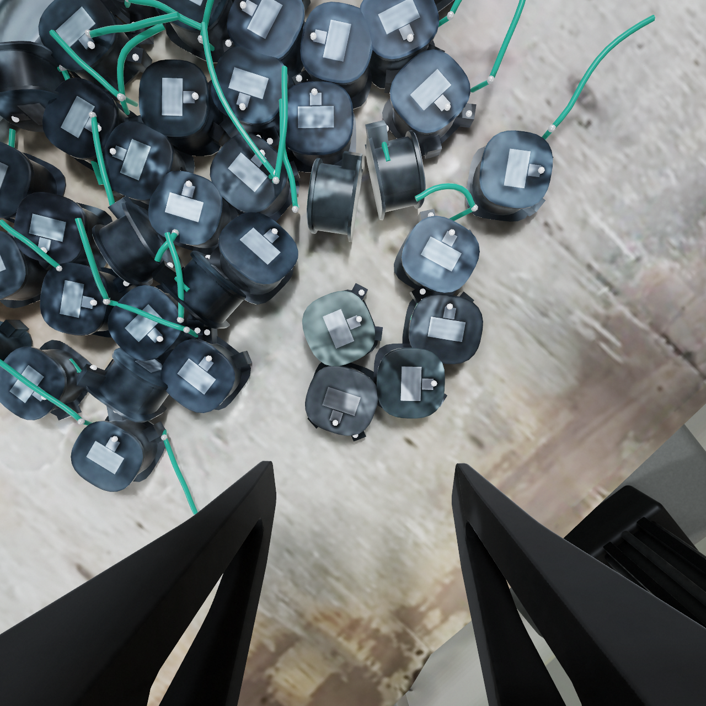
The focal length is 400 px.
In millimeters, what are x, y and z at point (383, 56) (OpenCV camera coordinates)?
(14, -134, 181)

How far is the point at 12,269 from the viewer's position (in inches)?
7.55

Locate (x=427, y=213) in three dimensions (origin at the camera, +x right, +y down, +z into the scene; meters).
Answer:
(0.037, -0.069, 0.197)

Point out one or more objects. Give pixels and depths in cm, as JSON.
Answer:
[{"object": "black component", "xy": [423, 326], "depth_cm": 18.9}]

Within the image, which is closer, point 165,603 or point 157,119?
point 165,603

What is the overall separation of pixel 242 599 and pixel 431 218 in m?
0.164

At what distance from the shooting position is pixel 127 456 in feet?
0.647

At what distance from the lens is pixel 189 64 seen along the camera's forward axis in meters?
0.183

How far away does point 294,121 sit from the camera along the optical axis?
18.4cm

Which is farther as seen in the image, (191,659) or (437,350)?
(437,350)

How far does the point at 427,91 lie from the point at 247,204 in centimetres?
9.6

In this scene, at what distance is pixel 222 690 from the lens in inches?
3.05

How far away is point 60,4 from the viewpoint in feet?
0.598

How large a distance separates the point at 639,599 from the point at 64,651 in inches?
2.78

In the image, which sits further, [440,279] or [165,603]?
[440,279]

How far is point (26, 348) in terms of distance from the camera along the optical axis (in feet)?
0.639

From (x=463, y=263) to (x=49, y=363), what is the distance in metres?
0.205

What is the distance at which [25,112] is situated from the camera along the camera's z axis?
0.622 ft
